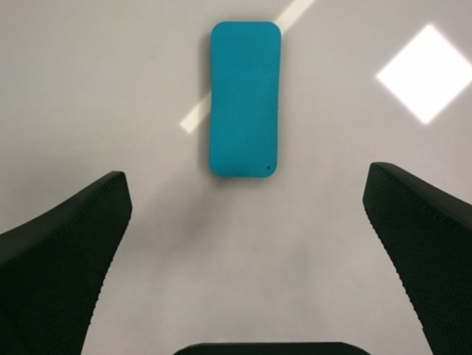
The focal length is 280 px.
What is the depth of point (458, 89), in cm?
20.6
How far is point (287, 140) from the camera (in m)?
0.216
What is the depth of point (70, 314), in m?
0.081
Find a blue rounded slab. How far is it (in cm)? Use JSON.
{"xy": [234, 69], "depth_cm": 19.6}
